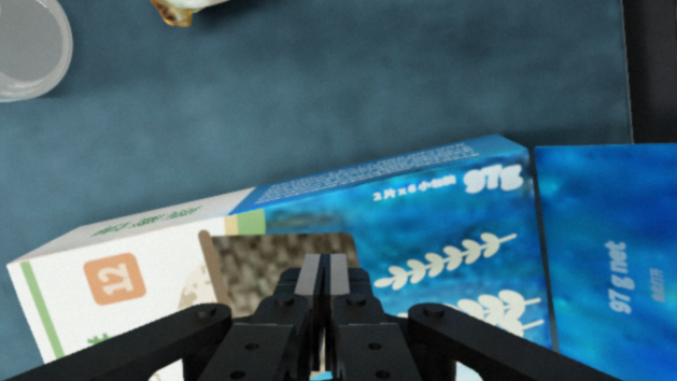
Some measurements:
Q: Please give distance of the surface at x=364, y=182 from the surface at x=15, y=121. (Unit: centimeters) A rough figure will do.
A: 17
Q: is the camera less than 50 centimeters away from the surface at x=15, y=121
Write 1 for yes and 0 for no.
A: 1
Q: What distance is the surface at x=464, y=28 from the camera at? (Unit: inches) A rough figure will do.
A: 9
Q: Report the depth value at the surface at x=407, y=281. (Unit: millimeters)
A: 190
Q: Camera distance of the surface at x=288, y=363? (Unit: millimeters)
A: 90
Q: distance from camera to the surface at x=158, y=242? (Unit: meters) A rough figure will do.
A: 0.19
